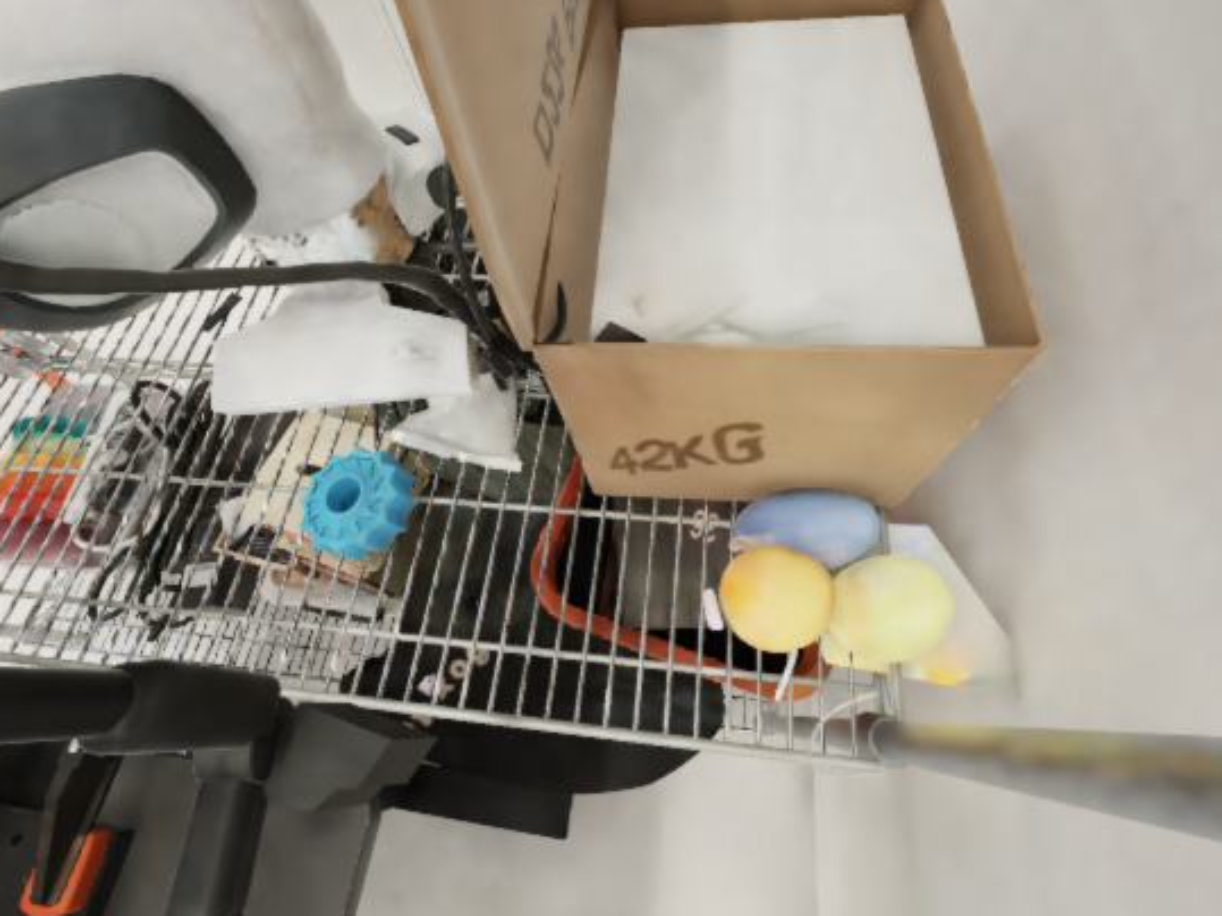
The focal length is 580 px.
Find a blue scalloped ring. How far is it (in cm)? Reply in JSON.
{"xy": [377, 490], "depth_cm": 43.8}
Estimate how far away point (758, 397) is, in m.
0.305
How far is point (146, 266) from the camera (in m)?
0.216
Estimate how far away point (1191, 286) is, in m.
0.259
